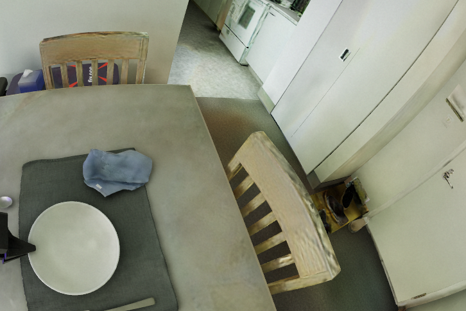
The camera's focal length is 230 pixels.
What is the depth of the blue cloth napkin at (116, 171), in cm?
53.7
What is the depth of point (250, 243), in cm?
54.8
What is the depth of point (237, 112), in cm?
207.6
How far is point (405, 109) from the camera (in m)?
1.065
